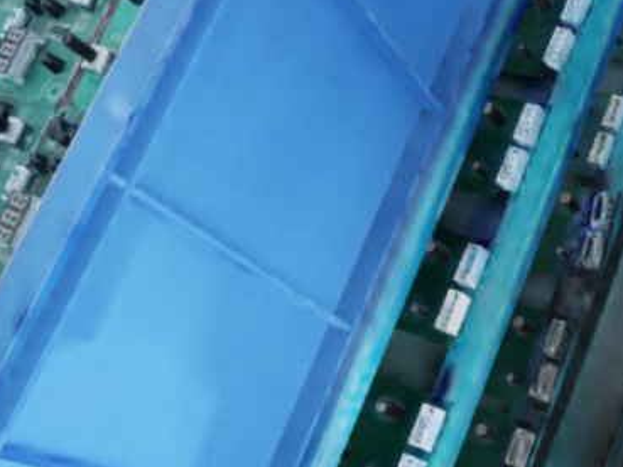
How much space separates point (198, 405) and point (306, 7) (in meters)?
0.157

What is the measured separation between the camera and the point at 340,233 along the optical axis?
1.586 ft

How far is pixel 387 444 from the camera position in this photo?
0.592m

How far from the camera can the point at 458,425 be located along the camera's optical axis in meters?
0.586

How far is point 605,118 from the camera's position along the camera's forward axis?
71.1 cm

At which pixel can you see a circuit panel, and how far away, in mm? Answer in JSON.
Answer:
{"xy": [27, 36], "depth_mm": 497}

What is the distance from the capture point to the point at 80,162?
0.337m

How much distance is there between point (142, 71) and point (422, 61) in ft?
0.643

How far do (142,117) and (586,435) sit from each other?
1.947 ft

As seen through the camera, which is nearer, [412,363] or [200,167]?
[200,167]

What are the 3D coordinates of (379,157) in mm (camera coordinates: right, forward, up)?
(30, 494, 34)

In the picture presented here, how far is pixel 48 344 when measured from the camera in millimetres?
336

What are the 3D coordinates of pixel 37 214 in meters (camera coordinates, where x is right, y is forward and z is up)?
(-0.080, 0.337, 0.006)

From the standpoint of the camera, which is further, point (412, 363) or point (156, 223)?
point (412, 363)

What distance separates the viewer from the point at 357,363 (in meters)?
0.488

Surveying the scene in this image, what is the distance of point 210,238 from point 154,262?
20 mm

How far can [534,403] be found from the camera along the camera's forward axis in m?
0.678
